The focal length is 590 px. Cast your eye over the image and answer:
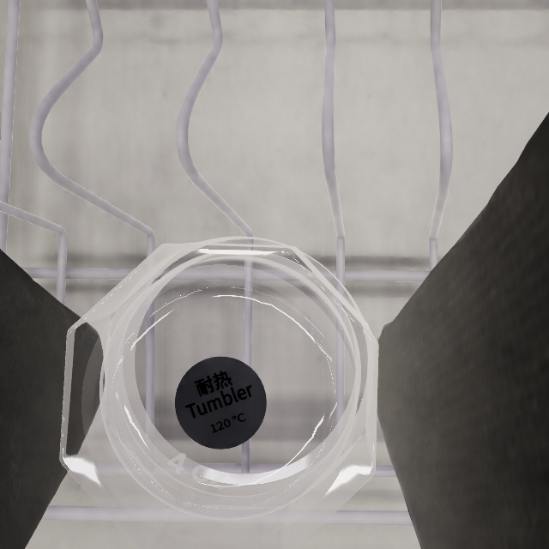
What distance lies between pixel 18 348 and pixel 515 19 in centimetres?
22.7

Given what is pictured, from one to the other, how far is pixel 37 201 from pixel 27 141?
0.077 feet

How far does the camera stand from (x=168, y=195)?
0.220 meters

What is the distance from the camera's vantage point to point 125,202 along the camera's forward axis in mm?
220

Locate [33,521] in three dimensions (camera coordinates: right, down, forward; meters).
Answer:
(-0.031, 0.032, 0.076)

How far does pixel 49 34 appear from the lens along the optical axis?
0.746 ft

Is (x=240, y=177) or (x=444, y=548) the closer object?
(x=444, y=548)

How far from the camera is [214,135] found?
22.3 cm

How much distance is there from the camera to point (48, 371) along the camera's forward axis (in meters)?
0.080

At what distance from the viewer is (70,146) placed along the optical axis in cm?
22.3

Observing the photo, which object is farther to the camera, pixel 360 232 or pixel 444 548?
pixel 360 232

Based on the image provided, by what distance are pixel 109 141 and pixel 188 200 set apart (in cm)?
3.7

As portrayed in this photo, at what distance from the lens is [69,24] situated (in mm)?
228

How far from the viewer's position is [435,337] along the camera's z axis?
68 mm

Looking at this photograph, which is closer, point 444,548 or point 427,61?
point 444,548

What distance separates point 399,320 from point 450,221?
14.6cm

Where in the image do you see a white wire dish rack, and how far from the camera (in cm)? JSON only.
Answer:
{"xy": [330, 30], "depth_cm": 15.1}

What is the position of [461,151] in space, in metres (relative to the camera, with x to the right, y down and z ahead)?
(0.070, -0.046, 0.222)
